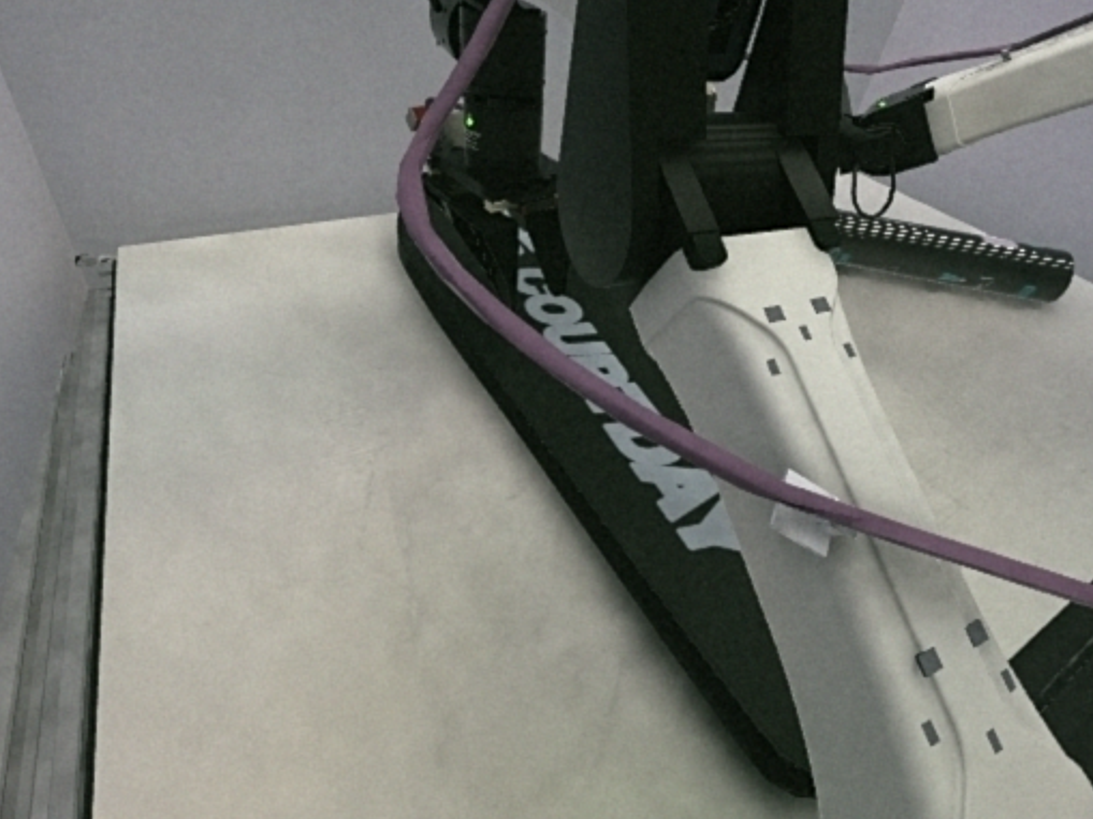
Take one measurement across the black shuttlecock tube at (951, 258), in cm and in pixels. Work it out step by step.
True size ≈ 6.6 cm
Opposite edges: (947, 283), (957, 230)
Apparent size = sqrt((957 - 947)^2 + (283 - 230)^2) = 54 px
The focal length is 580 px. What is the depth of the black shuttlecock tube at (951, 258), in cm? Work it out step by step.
Distance from the camera = focal length * true size / apparent size = 580 * 6.6 / 54 = 70.9 cm
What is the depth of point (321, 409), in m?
0.454
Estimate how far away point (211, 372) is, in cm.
47.2
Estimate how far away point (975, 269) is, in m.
0.711
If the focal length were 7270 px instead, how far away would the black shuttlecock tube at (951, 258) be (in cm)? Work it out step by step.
Distance from the camera = focal length * true size / apparent size = 7270 * 6.6 / 54 = 888.6 cm
